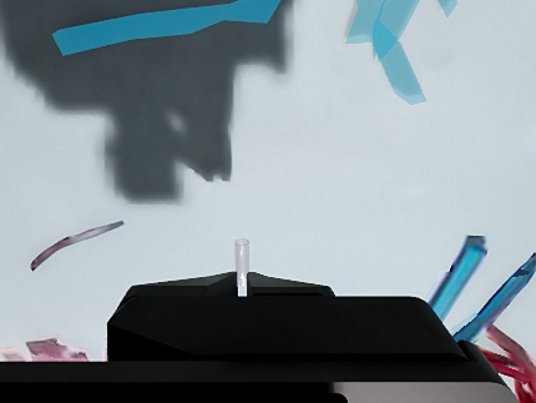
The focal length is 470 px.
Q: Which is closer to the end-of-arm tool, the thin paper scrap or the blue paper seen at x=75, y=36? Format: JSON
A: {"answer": "thin paper scrap"}
